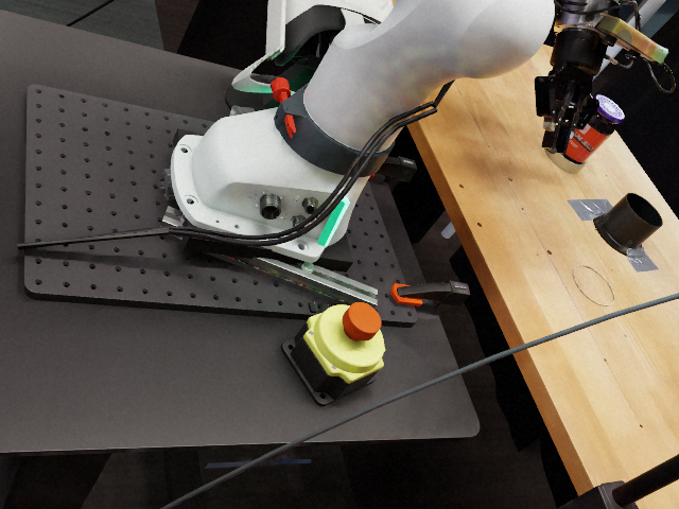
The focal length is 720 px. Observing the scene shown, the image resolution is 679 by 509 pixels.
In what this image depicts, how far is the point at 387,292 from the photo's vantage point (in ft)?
2.979

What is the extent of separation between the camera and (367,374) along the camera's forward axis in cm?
76.1

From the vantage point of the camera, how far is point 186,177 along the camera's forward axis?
2.621 feet

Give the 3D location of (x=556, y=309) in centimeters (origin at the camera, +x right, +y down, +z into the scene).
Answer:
(31.5, 7.9, 104.9)

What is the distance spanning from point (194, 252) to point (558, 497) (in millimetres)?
1555

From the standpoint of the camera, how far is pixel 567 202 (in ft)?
4.173

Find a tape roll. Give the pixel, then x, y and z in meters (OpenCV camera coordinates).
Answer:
(557, 157), at (0.402, -0.179, 1.334)

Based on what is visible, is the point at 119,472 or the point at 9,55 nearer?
the point at 9,55

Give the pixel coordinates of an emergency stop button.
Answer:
(344,336)

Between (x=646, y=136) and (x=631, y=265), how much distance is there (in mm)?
723

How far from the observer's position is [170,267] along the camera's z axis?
2.535 ft

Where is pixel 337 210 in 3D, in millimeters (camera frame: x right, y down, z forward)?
(-2, -48, 792)

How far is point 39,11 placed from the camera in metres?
2.317

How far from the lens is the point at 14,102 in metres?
0.837

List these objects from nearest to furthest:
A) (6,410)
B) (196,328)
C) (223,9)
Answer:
1. (6,410)
2. (196,328)
3. (223,9)

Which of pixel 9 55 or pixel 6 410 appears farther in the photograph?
pixel 9 55

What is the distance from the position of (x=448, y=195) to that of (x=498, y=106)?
35.1 cm

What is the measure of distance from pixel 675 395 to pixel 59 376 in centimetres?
84.4

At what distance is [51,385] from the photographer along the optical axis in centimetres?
64.2

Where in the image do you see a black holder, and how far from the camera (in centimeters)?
(629,211), 121.9 centimeters
